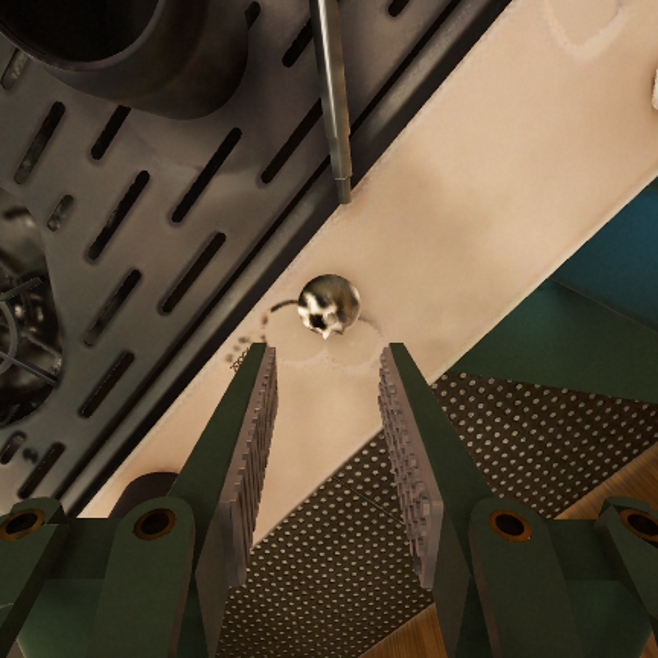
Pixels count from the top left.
TCP to pixel [396, 105] along tool axis	5.0 cm
Image vertical correction to aim the gripper at pixel [396, 105]	Up
lateral correction for pixel [396, 105]	Right
